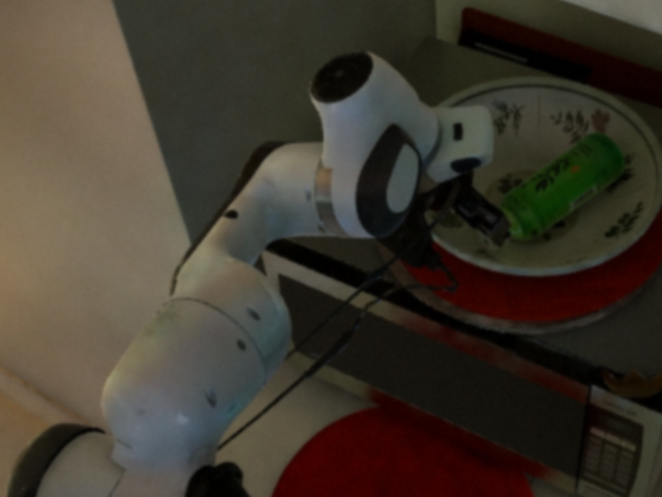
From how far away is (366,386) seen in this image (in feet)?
5.302

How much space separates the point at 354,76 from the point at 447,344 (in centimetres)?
43.1

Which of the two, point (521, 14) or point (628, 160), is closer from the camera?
point (628, 160)

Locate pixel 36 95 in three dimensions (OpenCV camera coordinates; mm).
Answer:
(-361, -187, 1422)

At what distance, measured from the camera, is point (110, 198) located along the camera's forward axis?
1509mm

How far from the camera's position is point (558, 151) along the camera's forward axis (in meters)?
1.508

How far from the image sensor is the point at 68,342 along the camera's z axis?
2083mm

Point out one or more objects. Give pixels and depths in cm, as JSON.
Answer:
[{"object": "greyish-brown mat", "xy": [599, 317], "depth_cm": 135.6}, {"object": "brownish-grey placemat", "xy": [525, 324], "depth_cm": 135.6}]

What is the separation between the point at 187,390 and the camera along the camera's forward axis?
0.893 meters

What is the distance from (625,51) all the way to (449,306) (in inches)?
19.09

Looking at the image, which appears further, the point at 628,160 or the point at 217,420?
the point at 628,160

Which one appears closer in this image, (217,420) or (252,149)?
(217,420)

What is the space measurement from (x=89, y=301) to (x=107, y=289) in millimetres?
104

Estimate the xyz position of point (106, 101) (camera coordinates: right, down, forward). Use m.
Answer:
(-0.257, -0.168, 1.322)

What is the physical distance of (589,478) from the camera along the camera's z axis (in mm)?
1474

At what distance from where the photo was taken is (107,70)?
126.6 cm

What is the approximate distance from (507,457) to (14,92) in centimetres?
80.2

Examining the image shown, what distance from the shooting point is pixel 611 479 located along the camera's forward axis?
1.445 metres
